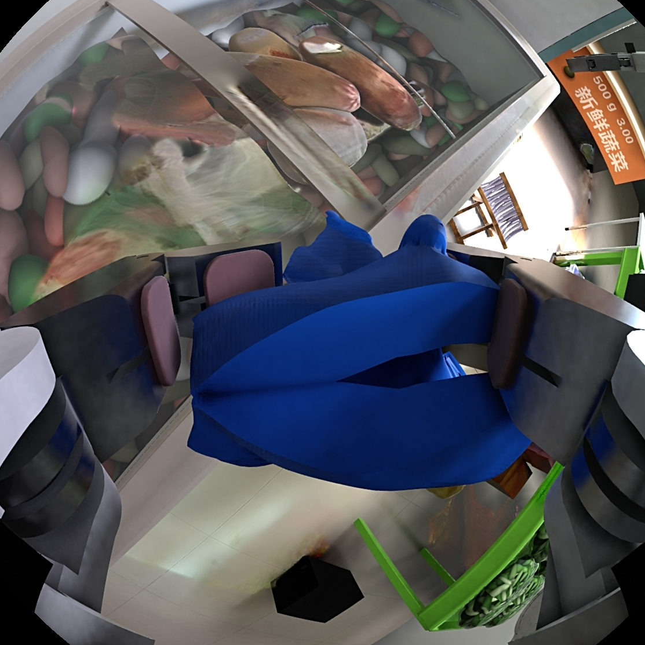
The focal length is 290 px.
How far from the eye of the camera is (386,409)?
74 mm

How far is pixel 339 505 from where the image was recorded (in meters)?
1.300

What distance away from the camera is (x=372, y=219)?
1.070ft

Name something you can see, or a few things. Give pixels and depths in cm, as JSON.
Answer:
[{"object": "black box", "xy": [296, 596], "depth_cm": 105.5}, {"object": "wooden stool", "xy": [496, 229], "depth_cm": 108.5}, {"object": "blue cloth", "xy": [361, 402], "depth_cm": 7.5}, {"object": "greens", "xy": [503, 587], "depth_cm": 57.5}]

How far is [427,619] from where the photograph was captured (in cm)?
63.9

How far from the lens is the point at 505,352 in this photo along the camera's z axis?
0.216 feet

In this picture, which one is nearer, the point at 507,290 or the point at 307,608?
the point at 507,290

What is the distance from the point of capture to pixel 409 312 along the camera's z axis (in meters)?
0.075

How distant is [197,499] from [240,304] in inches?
56.28

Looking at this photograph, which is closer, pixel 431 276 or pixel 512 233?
pixel 431 276

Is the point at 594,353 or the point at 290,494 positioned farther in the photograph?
the point at 290,494

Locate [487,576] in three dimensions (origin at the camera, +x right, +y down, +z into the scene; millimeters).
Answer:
(580, 930, 644)

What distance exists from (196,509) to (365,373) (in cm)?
146.7

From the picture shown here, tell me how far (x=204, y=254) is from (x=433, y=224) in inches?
3.38

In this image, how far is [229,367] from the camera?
0.250ft

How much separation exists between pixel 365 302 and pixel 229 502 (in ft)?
4.732

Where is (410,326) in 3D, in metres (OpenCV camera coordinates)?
(0.024, 0.001, 0.076)

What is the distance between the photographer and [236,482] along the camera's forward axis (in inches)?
45.20
